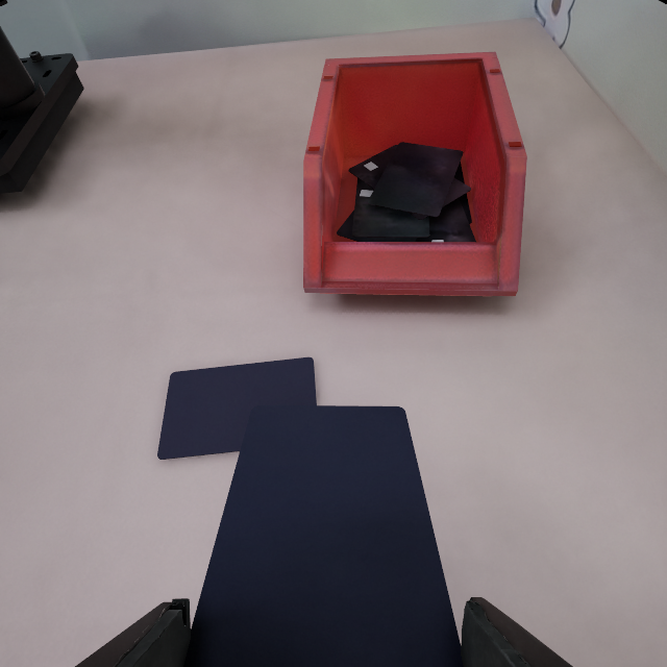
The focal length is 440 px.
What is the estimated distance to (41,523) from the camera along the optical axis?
21.8cm

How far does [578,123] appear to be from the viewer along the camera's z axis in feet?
1.281

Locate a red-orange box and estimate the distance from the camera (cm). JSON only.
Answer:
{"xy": [429, 110], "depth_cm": 34.5}

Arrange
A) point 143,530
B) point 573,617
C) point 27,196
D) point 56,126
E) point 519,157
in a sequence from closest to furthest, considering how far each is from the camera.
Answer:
point 573,617
point 143,530
point 519,157
point 27,196
point 56,126

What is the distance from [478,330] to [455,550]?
126mm

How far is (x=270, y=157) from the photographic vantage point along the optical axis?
1.293ft

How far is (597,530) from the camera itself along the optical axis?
0.198 m

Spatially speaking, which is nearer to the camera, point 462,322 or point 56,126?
point 462,322

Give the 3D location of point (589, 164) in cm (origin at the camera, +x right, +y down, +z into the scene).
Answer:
(20.7, -13.7, 35.5)

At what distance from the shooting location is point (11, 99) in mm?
370

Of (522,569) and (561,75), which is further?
(561,75)

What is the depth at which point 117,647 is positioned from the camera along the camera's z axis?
0.222 ft

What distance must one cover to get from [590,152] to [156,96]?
0.437 m

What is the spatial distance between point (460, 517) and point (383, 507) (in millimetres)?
107

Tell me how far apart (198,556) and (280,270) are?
0.183m

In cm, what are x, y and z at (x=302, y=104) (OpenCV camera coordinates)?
(-3.1, -23.3, 44.7)

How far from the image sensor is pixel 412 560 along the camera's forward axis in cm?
10.3

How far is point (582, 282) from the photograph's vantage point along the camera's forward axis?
283 millimetres
